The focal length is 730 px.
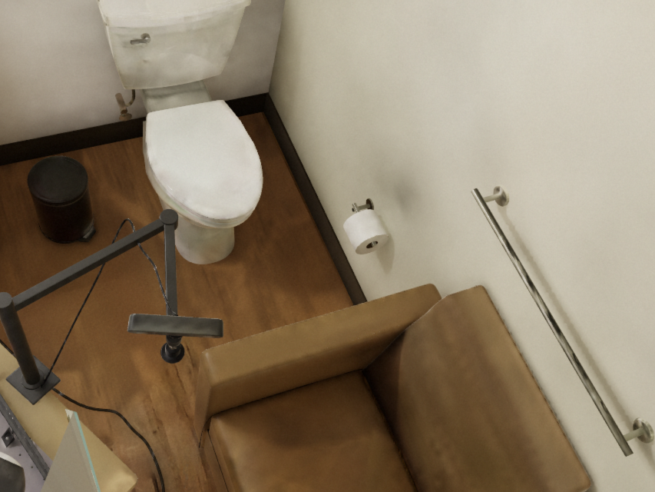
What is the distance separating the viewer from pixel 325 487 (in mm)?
2010

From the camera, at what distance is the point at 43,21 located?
7.771ft

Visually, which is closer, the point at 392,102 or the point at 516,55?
the point at 516,55

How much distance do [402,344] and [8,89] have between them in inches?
64.86

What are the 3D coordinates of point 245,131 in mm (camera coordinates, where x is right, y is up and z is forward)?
(-294, 408, 2615)

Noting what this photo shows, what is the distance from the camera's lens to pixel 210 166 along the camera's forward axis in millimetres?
2506

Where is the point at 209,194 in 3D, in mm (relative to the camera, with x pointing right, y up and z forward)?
(-396, 171, 2445)

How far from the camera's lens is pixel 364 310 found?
6.686ft

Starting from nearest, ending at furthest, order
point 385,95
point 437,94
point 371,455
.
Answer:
point 437,94
point 371,455
point 385,95

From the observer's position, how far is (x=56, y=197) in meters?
2.520

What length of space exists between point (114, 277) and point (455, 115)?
1468 millimetres

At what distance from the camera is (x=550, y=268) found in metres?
1.706

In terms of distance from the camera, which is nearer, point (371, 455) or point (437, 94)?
point (437, 94)

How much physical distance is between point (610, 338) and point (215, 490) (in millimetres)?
1417

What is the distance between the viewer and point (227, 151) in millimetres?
2554

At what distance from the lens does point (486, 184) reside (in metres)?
1.854

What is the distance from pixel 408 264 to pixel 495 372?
0.597m
